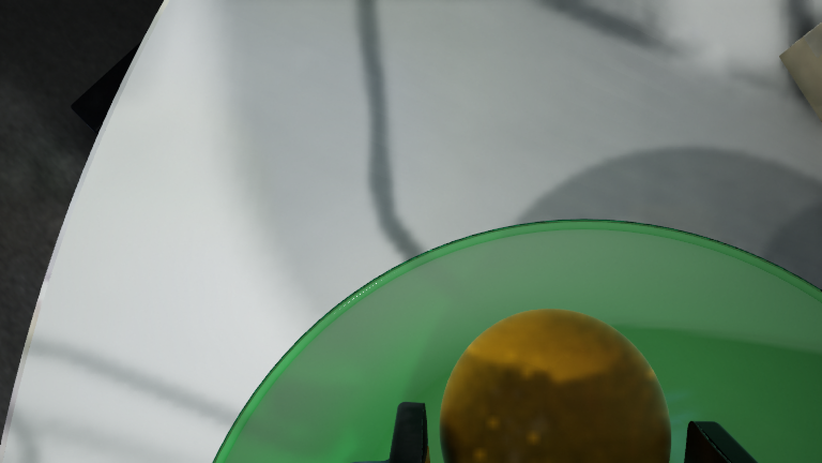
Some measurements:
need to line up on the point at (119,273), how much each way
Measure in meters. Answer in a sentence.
The lateral and vertical move bringing the gripper in line with the point at (119,273) is 0.135 m left and 0.033 m up.
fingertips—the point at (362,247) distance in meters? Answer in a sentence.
Distance from the claw tips to the point at (362,247) is estimated at 0.082 m.
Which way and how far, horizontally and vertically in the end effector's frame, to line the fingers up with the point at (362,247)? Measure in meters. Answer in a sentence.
The alignment correction needed for the point at (362,247) in gripper coordinates is 0.054 m left and 0.042 m up.
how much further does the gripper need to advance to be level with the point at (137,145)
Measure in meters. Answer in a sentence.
Along where the gripper points, the separation between its tips and the point at (137,145) is 0.056 m.
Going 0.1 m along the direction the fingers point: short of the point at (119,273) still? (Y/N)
N.
